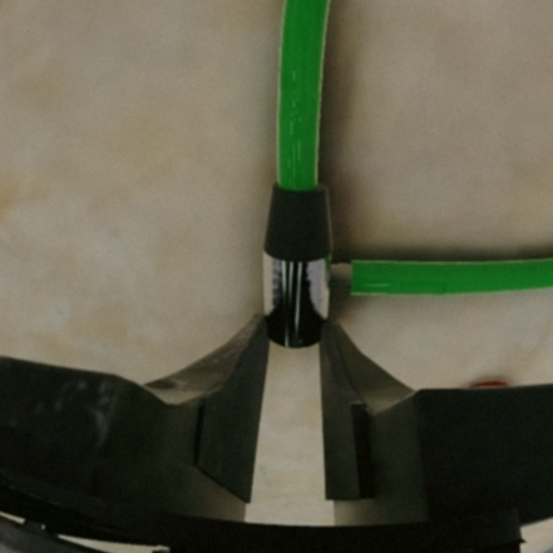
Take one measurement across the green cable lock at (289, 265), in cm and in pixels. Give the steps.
Actual size: about 2.2 cm
Edge pixels: (263, 265), (330, 265)
Size in the image = 330 - 263 = 67 px
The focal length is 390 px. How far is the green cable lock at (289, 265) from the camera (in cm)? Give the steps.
Depth = focal length * actual size / size in the image = 390 * 2.2 / 67 = 12.8 cm
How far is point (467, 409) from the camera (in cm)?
3.4
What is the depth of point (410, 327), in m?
0.159
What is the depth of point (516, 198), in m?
0.133
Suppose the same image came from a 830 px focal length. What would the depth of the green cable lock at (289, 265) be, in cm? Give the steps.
Depth = focal length * actual size / size in the image = 830 * 2.2 / 67 = 27.3 cm
